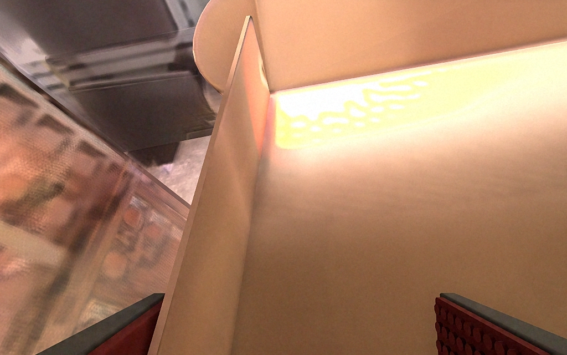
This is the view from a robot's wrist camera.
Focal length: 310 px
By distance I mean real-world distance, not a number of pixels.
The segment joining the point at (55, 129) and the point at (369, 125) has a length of 7.8 inches.
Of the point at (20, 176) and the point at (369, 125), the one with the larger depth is the point at (369, 125).
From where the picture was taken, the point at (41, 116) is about 7.3 inches away.
